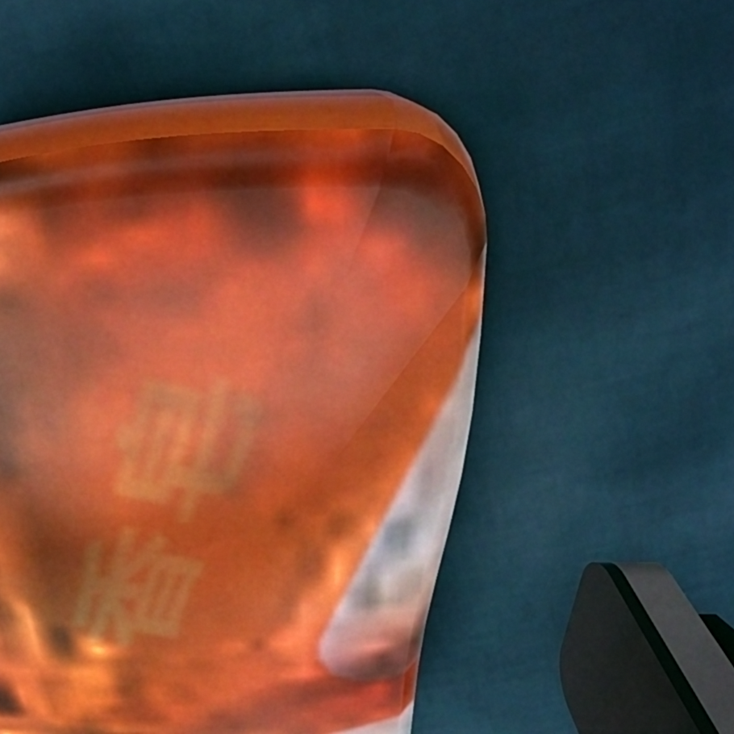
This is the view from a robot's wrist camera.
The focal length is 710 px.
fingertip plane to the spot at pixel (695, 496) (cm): 1.6
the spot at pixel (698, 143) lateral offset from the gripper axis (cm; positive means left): -5.5
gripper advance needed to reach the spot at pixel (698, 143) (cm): 1.6
